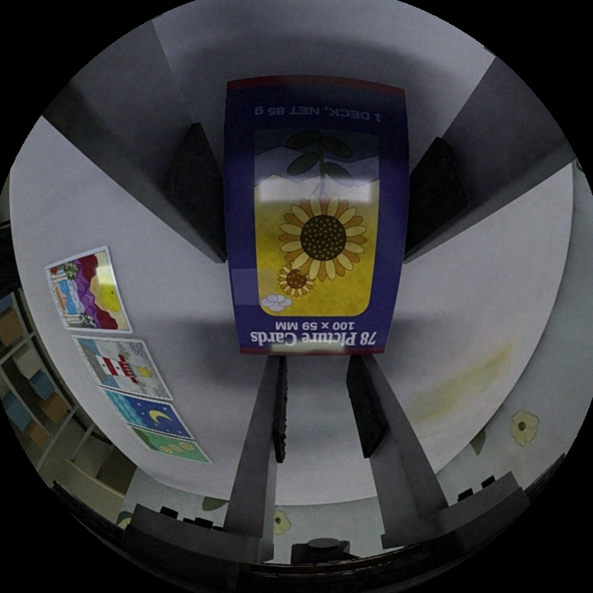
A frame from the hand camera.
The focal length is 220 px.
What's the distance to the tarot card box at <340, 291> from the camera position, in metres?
0.072 m
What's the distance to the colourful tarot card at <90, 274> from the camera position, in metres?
0.093 m
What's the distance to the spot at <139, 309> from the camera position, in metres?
0.105 m
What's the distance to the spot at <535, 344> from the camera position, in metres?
0.135 m
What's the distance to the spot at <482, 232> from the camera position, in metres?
0.090 m
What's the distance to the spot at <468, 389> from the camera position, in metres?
0.146 m
